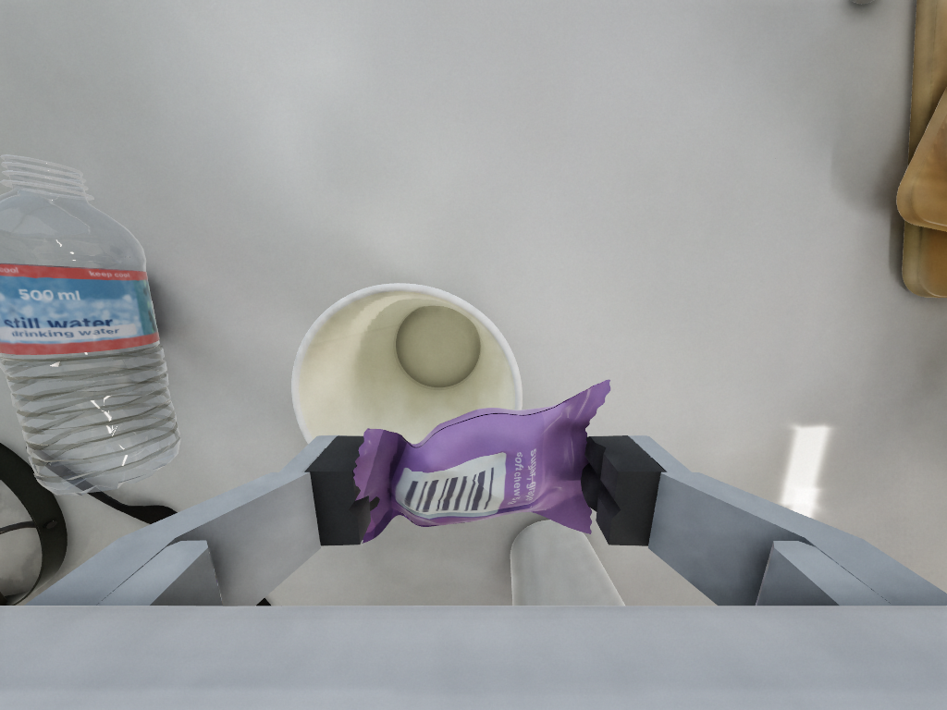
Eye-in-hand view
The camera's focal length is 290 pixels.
From the end effector fingertips to the clear plastic water bottle seen at column 50, row 354 it is 249 mm.
